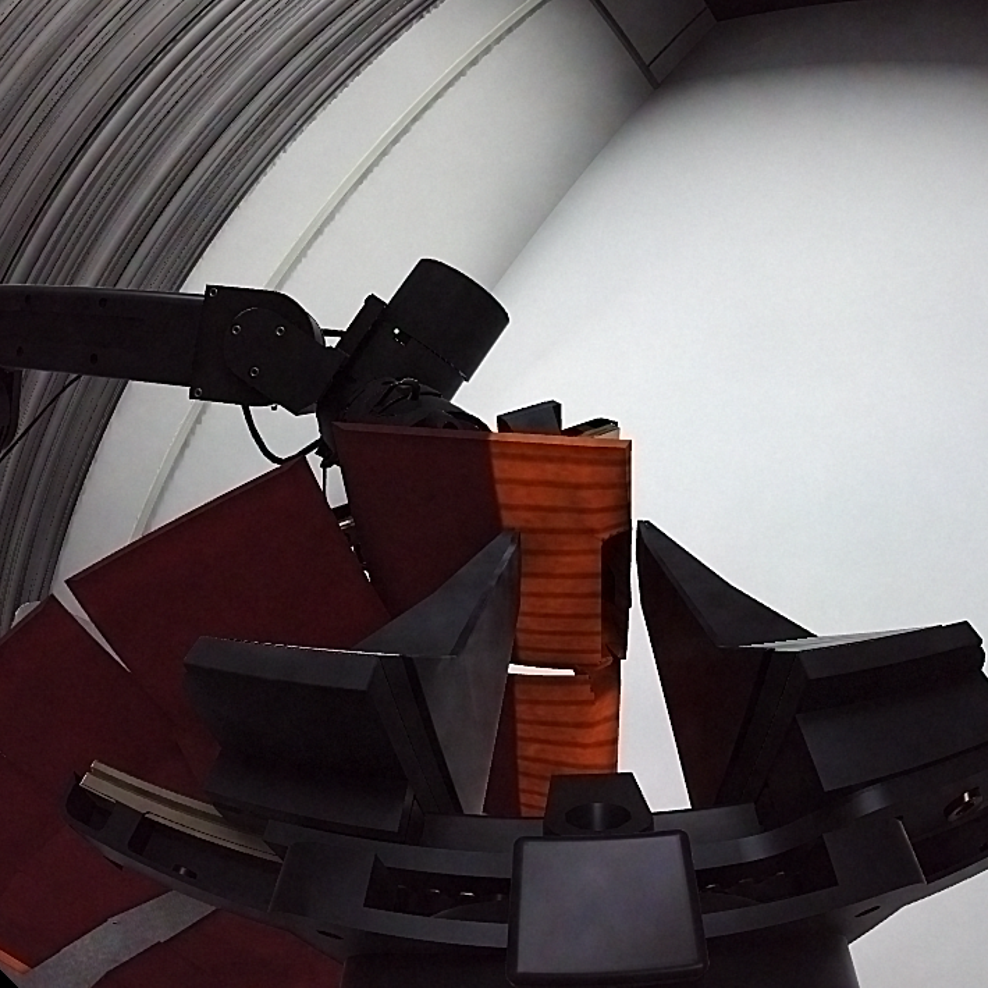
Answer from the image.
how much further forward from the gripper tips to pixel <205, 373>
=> 4.3in
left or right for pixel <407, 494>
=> Left
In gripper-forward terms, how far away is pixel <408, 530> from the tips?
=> 0.4in
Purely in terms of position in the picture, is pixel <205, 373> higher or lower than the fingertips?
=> Higher
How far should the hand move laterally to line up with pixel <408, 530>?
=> 1.8in to the left
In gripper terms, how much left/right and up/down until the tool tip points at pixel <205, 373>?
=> 7.3in to the left, then 0.8in up
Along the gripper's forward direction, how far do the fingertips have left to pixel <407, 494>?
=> 0.3in
